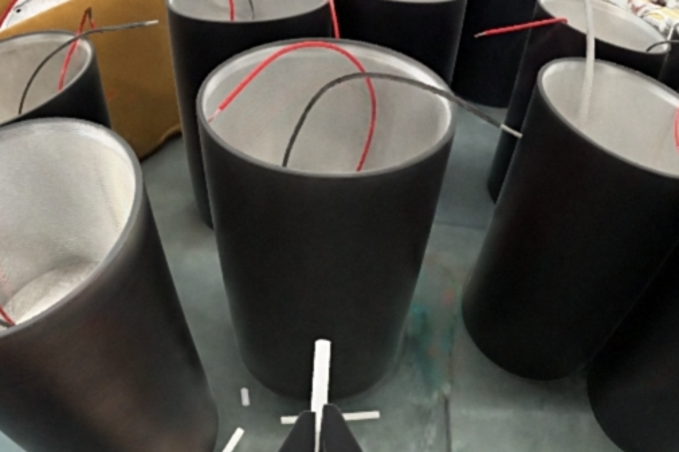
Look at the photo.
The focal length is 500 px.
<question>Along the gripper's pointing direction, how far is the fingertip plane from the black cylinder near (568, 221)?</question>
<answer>Something like 9.6 centimeters.</answer>
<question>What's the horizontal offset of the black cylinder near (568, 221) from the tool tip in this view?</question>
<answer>Should be 10.0 centimeters right.</answer>
